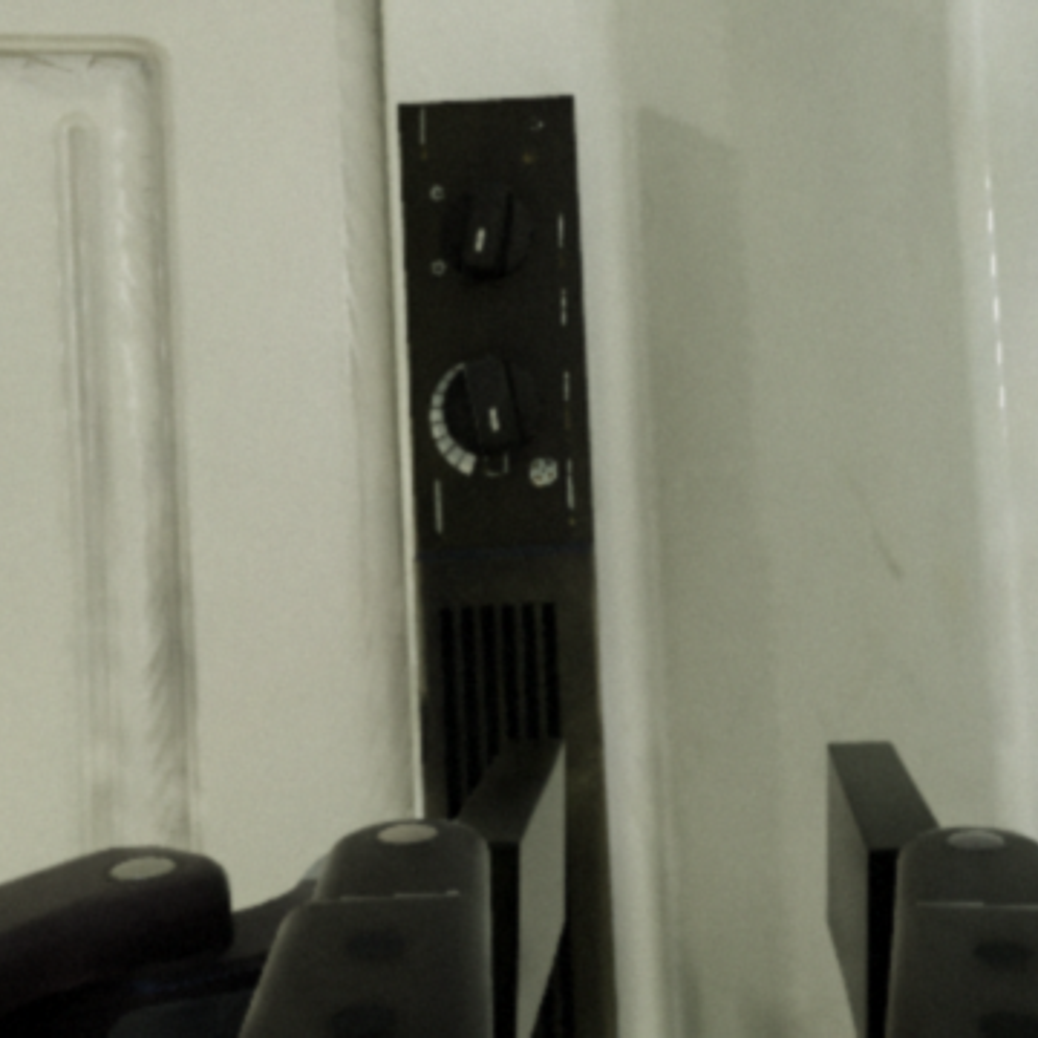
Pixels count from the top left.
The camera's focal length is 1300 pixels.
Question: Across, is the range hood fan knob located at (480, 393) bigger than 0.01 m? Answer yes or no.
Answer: Yes

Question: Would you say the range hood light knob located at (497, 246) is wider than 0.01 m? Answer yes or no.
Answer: Yes

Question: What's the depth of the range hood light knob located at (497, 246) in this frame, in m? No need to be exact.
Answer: Around 0.37 m

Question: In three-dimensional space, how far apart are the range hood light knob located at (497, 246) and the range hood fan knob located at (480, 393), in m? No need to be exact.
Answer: Around 0.04 m

